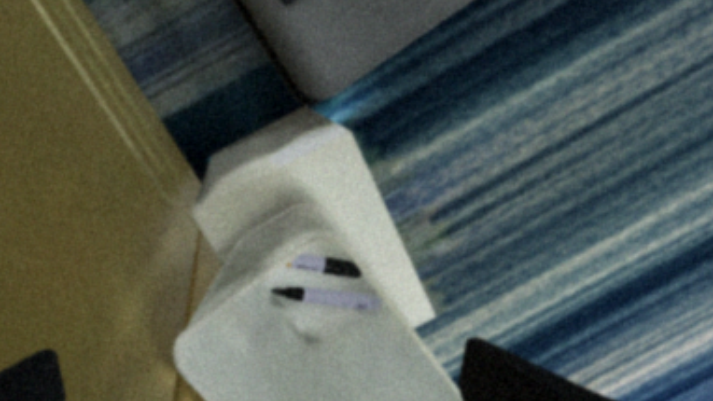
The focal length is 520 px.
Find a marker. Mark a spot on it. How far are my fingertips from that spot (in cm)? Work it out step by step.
Where the fingertips would meet: pixel (265, 367), depth ≈ 11.5 cm
Marker: pixel (314, 299), depth ≈ 55.2 cm
Ahead = object depth - fingertip depth = 55.2 - 11.5 = 43.7 cm
Right of the fingertips ≈ 3.7 cm
Down from the fingertips ≈ 5.1 cm
Straight-line distance = √(ahead² + right² + down²) = √(43.7² + 3.7² + 5.1²) = 44.2 cm
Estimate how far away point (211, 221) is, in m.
0.537
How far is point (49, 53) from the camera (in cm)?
50.1
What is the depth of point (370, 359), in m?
0.526
